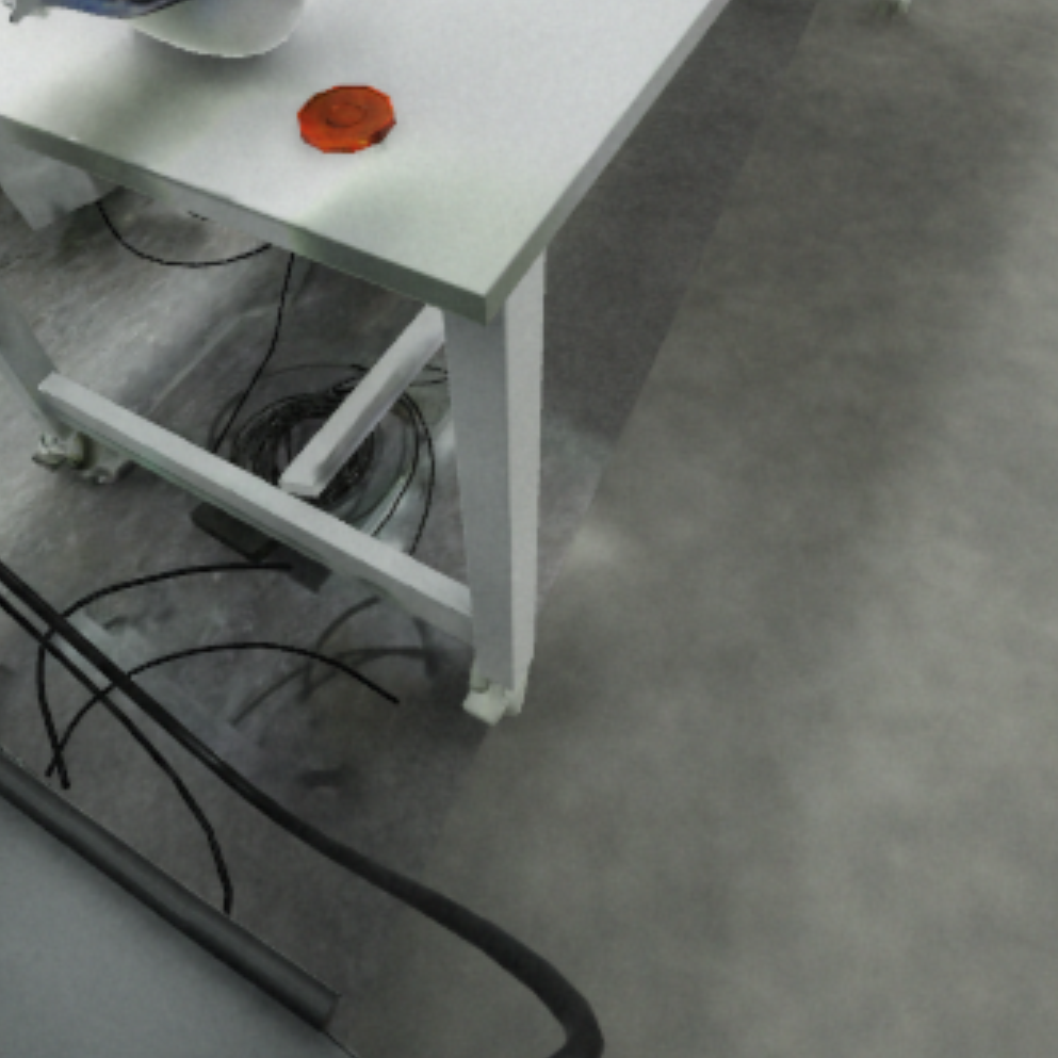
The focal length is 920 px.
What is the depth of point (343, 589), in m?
1.210
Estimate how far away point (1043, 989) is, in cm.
88.9
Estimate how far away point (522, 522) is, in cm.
75.8
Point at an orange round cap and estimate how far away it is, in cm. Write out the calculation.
Position in the image: (359, 123)
Opposite edges: (297, 119), (396, 119)
Size in the image = 396 - 297 = 99 px
Physical size: about 6.4 cm
Depth = focal length * physical size / size in the image = 920 * 6.4 / 99 = 59.5 cm
